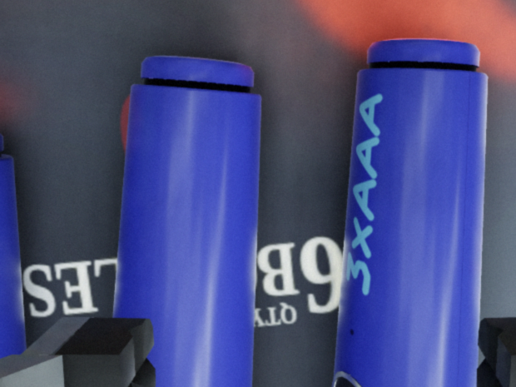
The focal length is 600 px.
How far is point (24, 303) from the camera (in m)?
0.176
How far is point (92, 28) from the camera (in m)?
0.165
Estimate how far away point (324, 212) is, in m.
0.173
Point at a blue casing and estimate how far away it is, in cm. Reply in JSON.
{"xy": [426, 101], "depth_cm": 13.4}
